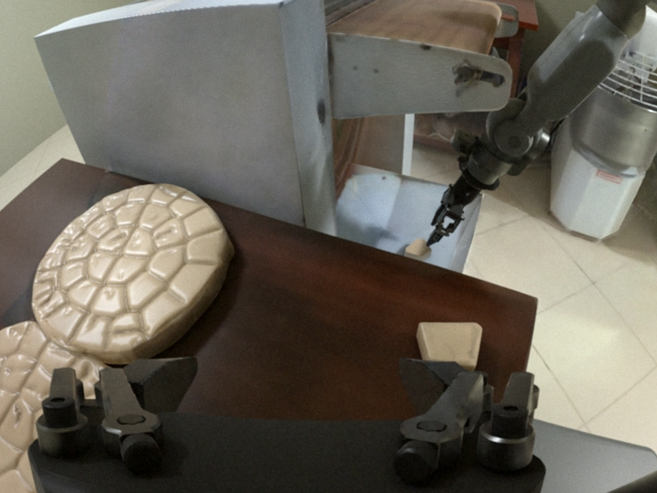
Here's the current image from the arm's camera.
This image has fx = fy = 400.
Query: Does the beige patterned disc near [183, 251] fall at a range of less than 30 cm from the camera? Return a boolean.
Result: False
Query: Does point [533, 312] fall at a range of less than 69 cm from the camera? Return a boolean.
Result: True
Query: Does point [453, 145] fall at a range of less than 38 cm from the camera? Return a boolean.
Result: False
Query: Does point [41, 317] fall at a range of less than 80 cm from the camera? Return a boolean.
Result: True
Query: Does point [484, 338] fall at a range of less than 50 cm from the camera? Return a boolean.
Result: True
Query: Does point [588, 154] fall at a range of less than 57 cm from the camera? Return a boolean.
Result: False
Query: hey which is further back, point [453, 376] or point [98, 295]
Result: point [98, 295]
